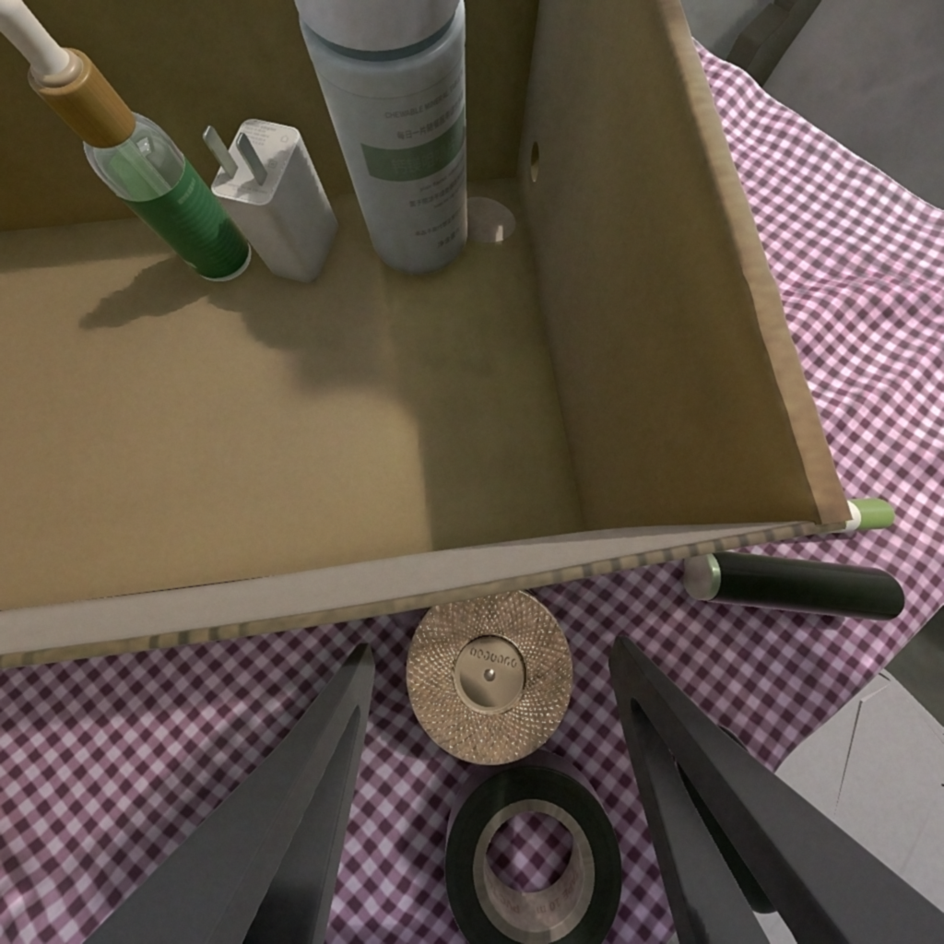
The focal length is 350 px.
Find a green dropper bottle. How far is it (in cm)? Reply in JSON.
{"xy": [157, 166], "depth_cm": 13.1}
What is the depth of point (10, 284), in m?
0.181
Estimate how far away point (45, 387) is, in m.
0.170
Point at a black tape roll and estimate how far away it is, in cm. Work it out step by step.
Pixel: (586, 889)
Edges: (446, 846), (619, 846)
Span in the image = 619 - 446 = 173 px
Physical span: about 6.2 cm
Distance from the camera = focal length * physical span / span in the image = 350 * 6.2 / 173 = 12.5 cm
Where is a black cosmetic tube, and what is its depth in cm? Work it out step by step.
Pixel: (726, 585)
Edges: (722, 602), (728, 551)
Span in the image = sqrt((728 - 722)^2 + (602 - 551)^2) = 51 px
Physical span: about 2.1 cm
Distance from the camera = focal length * physical span / span in the image = 350 * 2.1 / 51 = 14.4 cm
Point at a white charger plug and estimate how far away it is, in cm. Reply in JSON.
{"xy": [267, 154], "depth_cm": 14.3}
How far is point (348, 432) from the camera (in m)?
0.166
